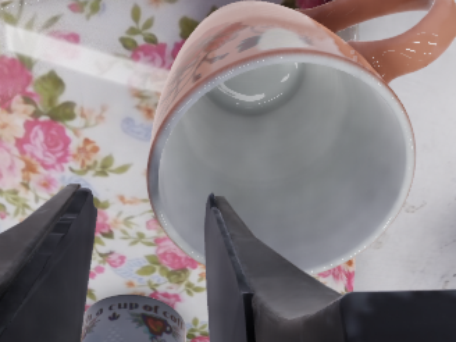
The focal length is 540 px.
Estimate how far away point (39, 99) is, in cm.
25.5
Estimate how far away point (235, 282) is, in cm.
9.4
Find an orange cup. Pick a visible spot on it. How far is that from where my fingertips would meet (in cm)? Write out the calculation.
Where the fingertips would meet: pixel (149, 183), depth ≈ 14.9 cm
Orange cup: pixel (328, 157), depth ≈ 21.0 cm
Ahead = object depth − fingertip depth = 21.0 − 14.9 = 6.1 cm
Right of the fingertips ≈ 6.5 cm
Down from the fingertips ≈ -0.7 cm
Distance = √(ahead² + right² + down²) = √(6.1² + 6.5² + (-0.7)²) = 8.9 cm
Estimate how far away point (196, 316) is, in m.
0.339
